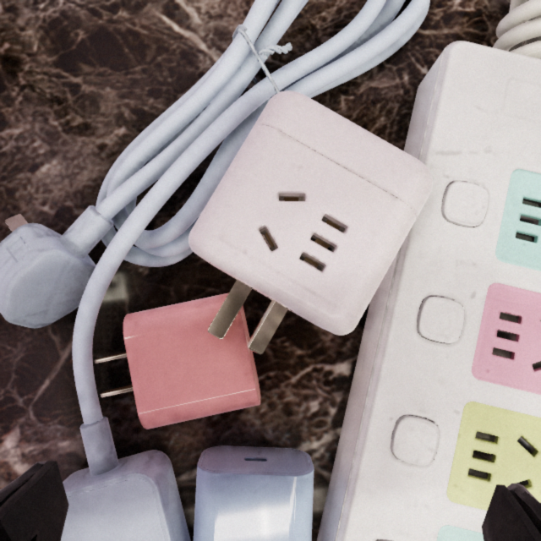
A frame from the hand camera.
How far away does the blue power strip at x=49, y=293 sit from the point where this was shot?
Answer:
15.0cm
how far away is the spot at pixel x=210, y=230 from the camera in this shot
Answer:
11.8cm
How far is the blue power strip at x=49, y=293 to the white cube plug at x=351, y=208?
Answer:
11.1cm
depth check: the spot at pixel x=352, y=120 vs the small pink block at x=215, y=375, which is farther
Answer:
the spot at pixel x=352, y=120
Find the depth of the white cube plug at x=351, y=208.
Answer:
11.9cm
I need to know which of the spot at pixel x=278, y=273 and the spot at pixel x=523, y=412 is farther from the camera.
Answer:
the spot at pixel x=523, y=412
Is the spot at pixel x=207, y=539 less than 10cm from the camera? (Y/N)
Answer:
N
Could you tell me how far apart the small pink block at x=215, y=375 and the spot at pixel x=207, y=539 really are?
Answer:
5.5cm
